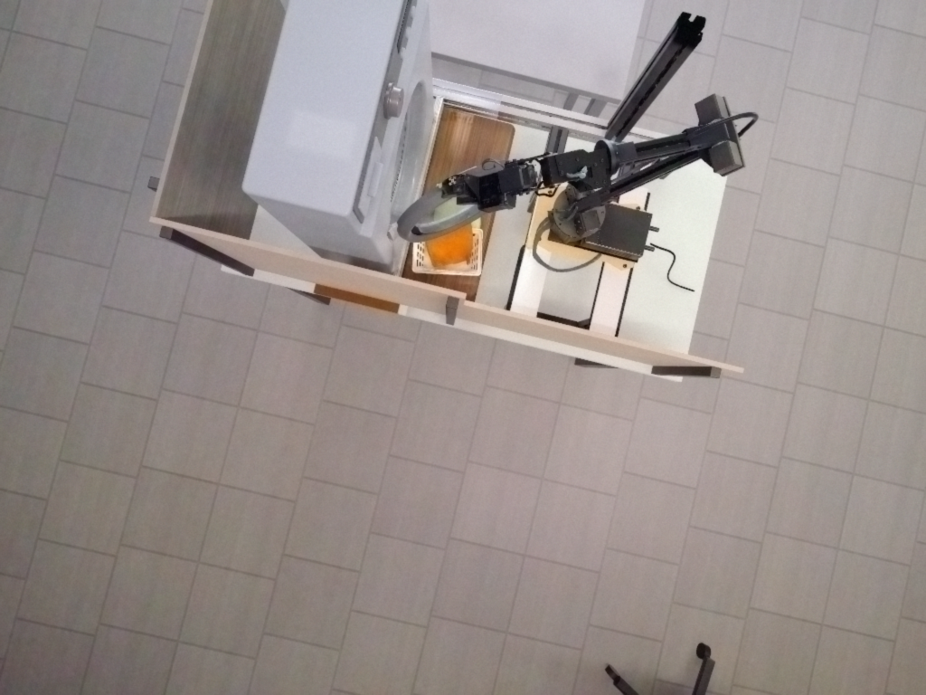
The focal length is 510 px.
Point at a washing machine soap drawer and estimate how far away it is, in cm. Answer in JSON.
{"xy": [366, 190], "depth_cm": 69.7}
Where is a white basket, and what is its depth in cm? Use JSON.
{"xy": [450, 268], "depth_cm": 113.6}
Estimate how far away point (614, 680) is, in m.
1.913
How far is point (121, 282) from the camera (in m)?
1.967
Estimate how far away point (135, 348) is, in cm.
196.0
